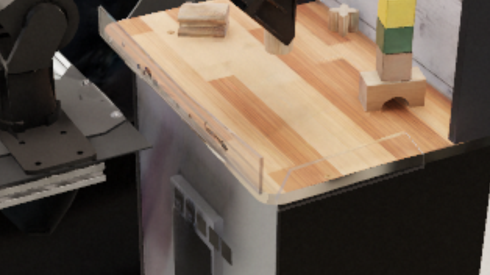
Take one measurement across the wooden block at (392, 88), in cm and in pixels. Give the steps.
Actual size ≈ 6.5 cm
Opposite edges: (359, 92), (425, 85)
Size in pixels = sqrt((425 - 359)^2 + (92 - 85)^2) = 66 px
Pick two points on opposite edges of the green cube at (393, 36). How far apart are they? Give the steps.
Actual size ≈ 3.6 cm
Opposite edges: (376, 35), (413, 38)
Size in pixels = sqrt((413 - 376)^2 + (38 - 35)^2) = 37 px
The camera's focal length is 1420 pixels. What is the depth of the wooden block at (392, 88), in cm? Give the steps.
Distance = focal length * actual size / size in pixels = 1420 * 6.5 / 66 = 139.8 cm
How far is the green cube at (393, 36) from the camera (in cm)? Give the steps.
Distance = focal length * actual size / size in pixels = 1420 * 3.6 / 37 = 138.2 cm
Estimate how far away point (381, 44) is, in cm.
137.5
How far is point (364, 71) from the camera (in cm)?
147.6
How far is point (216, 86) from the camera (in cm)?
145.5
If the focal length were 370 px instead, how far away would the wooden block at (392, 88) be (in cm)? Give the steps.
Distance = focal length * actual size / size in pixels = 370 * 6.5 / 66 = 36.4 cm
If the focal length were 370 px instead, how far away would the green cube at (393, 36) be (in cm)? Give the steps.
Distance = focal length * actual size / size in pixels = 370 * 3.6 / 37 = 36.0 cm
